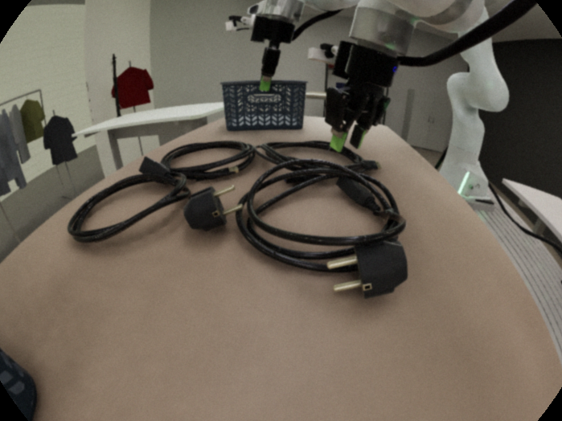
Query: Next: depth of the black coiled cable near (198, 170) minus depth of point (492, 248). Answer in a sentence.
Result: The front-to-back separation from point (492, 248) back to the black coiled cable near (198, 170) is 0.114 metres.
Query: how far away is the blue-grey plastic basket near (257, 117) from the camera in this shot
Answer in a sentence.
Result: Measured from the camera, the blue-grey plastic basket near (257, 117) is 0.534 metres away.
Query: please estimate depth for point (367, 137)
Answer in a sentence.
Result: Relative to the camera, point (367, 137) sits at a depth of 0.530 metres.
Query: What's the z-distance of the black power cable near (200, 212) from the camera? Answer in a sentence.
Result: Looking through the camera, the black power cable near (200, 212) is about 0.175 metres away.
Query: Give me the depth of point (367, 30). Answer in a sentence.
Result: Point (367, 30) lies at roughly 0.212 metres from the camera.
